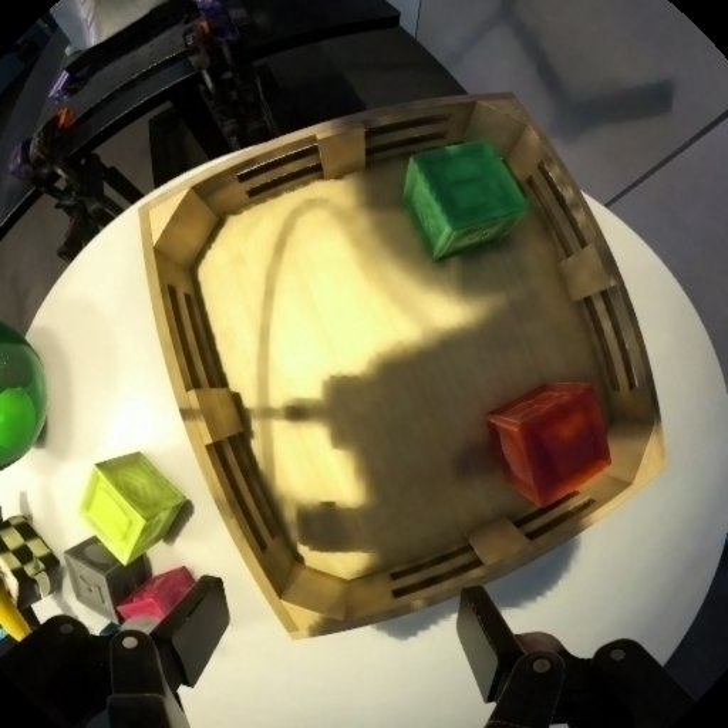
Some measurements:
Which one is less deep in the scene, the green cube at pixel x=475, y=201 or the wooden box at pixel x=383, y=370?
green cube
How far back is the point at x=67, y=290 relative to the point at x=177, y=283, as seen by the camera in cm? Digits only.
3.2
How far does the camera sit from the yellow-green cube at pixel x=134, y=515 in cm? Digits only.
15.7
